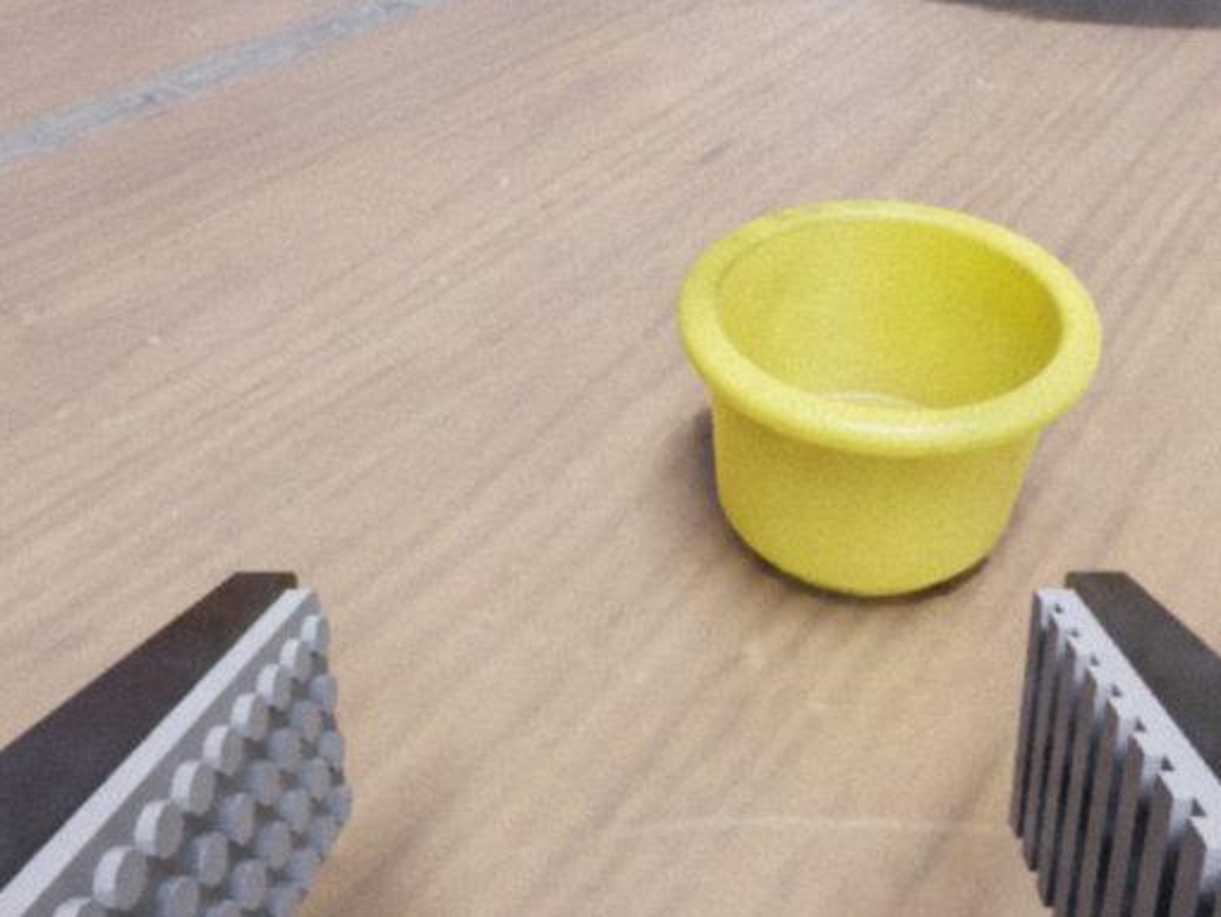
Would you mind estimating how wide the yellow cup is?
2.0 in, roughly.
